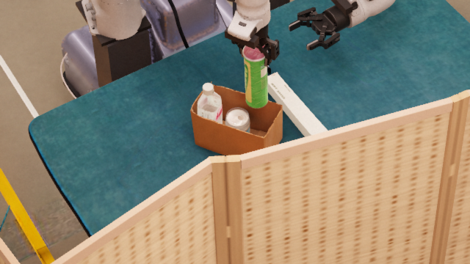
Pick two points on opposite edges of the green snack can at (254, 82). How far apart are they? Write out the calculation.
Actual span ≈ 6.2 cm
Endpoints: (245, 83), (267, 82)
Span in the image = √((267 - 245)² + (83 - 82)²) = 22 px
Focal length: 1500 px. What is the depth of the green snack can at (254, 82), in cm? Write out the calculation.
Depth = focal length × actual span / span in the image = 1500 × 6.2 / 22 = 422.7 cm
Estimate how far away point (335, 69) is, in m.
4.53
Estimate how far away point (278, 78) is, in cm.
445.3
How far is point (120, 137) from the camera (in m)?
4.38
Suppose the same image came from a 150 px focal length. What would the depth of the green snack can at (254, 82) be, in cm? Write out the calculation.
Depth = focal length × actual span / span in the image = 150 × 6.2 / 22 = 42.3 cm
